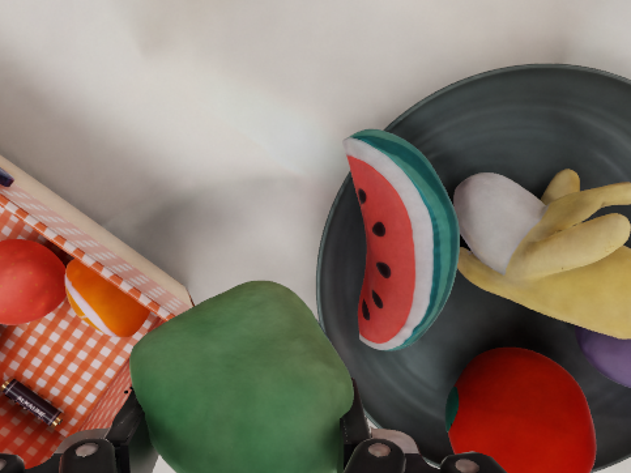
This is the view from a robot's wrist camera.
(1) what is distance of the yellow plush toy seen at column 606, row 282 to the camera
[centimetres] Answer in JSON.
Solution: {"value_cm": 26.0}
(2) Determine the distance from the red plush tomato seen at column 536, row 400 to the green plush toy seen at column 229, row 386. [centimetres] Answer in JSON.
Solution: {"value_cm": 20.6}
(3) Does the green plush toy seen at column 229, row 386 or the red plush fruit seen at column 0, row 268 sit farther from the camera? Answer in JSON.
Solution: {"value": "red plush fruit"}
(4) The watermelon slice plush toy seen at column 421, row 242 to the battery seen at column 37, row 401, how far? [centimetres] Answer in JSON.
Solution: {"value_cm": 26.9}
